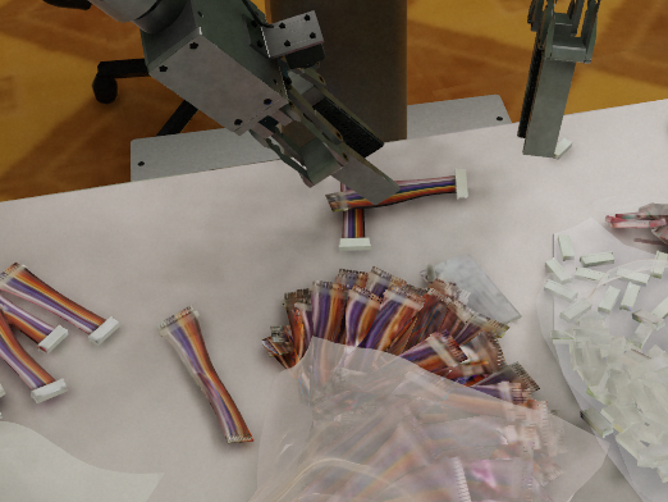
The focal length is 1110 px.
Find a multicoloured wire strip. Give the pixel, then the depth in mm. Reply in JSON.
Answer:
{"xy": [17, 273], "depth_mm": 782}

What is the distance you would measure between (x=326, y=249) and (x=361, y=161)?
0.262ft

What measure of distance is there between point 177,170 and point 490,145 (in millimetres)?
776

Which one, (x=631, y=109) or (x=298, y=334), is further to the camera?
(x=631, y=109)

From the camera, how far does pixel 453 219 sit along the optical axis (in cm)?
80.7

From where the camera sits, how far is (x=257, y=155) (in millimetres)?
1578

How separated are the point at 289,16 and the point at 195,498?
0.598 metres

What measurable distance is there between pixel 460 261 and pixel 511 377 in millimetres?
119

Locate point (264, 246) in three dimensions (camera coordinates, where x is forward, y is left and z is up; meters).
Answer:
(0.795, 0.050, 0.003)

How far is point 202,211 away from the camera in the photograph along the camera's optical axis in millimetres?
825

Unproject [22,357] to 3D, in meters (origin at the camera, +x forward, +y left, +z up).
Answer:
(0.722, 0.203, -0.070)

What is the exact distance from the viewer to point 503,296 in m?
0.748

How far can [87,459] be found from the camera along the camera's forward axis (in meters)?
0.669

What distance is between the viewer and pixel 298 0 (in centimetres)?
109.7

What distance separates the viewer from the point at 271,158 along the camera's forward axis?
157.3 cm

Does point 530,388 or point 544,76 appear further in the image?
point 544,76

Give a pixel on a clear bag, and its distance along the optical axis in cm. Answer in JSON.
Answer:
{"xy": [465, 465], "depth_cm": 57.3}

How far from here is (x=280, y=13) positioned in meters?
1.105
